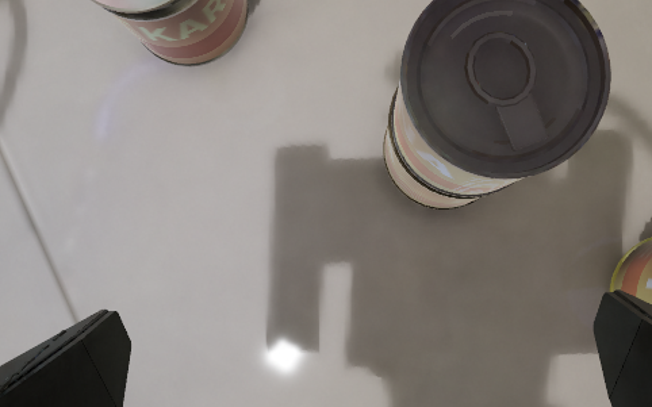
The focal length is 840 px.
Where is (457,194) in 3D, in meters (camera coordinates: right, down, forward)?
(0.045, -0.003, 0.287)

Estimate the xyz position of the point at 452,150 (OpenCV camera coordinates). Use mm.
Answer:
(33, -14, 216)

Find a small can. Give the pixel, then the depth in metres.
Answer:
(402, 180), 0.333 metres

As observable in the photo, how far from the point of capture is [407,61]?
217 millimetres

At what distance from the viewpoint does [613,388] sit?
0.141 m

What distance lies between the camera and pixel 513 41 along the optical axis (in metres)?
0.215

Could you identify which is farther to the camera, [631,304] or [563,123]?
[563,123]

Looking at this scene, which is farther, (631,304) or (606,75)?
(606,75)

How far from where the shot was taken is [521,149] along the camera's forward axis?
8.48 inches

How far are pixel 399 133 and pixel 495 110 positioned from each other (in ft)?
0.176

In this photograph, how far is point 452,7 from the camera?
0.218 meters

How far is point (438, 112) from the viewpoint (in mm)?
217

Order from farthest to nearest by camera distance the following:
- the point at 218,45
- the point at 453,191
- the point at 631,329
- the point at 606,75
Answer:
1. the point at 218,45
2. the point at 453,191
3. the point at 606,75
4. the point at 631,329

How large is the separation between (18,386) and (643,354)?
90mm

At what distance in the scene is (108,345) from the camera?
0.470 feet

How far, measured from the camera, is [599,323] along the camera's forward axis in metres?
0.149

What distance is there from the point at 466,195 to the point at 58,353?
0.188 m

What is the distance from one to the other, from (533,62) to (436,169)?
0.150 feet
